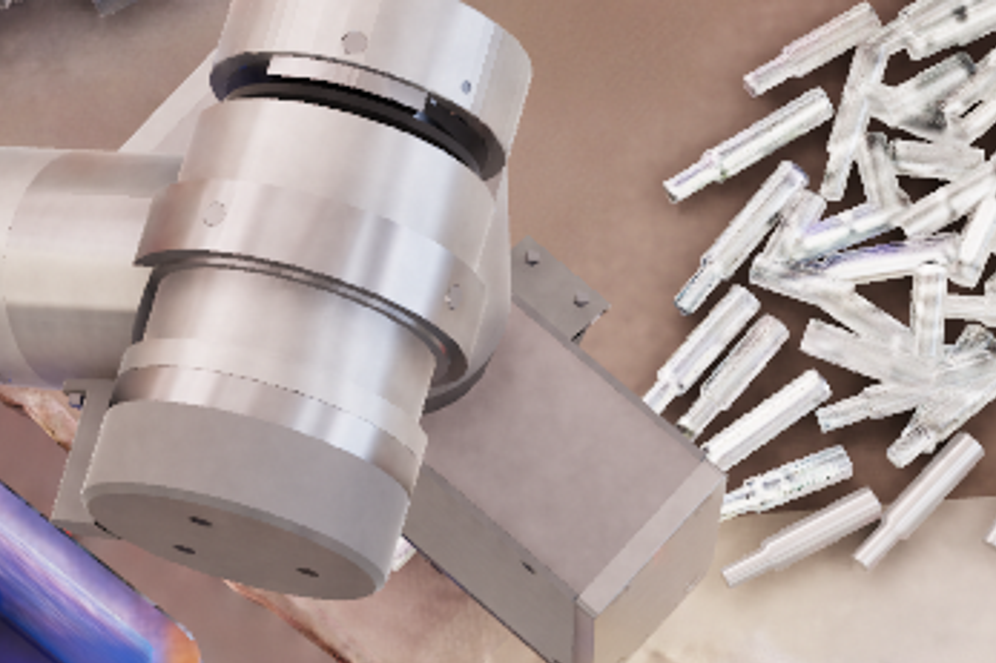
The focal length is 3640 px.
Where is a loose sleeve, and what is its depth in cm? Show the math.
Position in the image: (851, 24)
Edge pixels: (746, 88), (875, 14)
Size in the image = √((875 − 746)² + (88 − 14)²) = 149 px
Physical size ≈ 4.0 cm
Depth = focal length × physical size / size in the image = 3640 × 4.0 / 149 = 97.7 cm
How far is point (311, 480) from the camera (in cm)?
61.7
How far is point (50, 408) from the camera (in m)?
0.983
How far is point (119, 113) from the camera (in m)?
1.002
